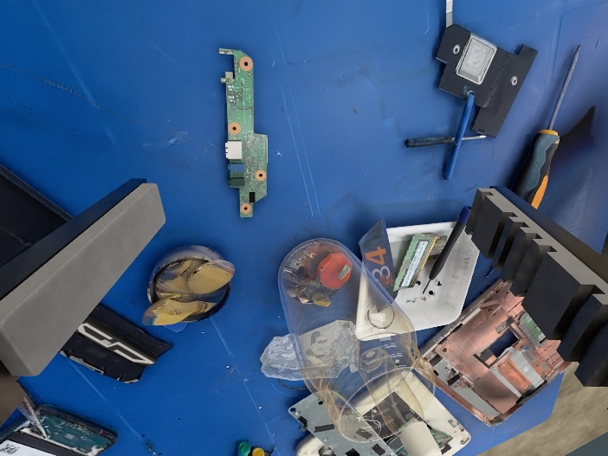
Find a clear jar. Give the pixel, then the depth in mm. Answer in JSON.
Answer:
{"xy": [328, 317], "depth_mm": 190}

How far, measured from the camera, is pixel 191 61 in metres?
0.200

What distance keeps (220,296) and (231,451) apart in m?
0.244

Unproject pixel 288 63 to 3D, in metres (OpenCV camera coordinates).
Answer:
(-0.010, -0.113, 0.214)

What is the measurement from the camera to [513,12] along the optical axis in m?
0.238

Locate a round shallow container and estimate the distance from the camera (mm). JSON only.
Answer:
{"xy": [184, 296], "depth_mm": 244}

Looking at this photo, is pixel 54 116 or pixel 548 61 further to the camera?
pixel 548 61

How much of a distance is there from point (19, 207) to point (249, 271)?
0.162 meters

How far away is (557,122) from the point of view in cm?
29.6

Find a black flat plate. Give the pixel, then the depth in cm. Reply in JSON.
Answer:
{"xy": [501, 73], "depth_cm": 25.4}

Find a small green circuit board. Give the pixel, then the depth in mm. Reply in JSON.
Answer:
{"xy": [240, 120], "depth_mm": 218}

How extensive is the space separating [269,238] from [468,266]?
0.690 feet

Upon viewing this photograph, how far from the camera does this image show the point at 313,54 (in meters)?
0.215

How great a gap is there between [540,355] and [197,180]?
55.2cm

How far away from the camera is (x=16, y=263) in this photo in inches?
1.92

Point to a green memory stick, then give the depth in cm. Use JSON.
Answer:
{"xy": [407, 273], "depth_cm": 31.5}

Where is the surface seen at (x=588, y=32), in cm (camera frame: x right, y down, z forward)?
(24.7, -17.0, 26.3)

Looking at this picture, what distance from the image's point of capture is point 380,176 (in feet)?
0.890

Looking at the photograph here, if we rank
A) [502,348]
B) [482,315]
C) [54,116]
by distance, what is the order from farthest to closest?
1. [502,348]
2. [482,315]
3. [54,116]

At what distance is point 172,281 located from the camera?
239 millimetres

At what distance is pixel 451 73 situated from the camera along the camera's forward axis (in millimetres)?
242

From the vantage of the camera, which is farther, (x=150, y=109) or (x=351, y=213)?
(x=351, y=213)
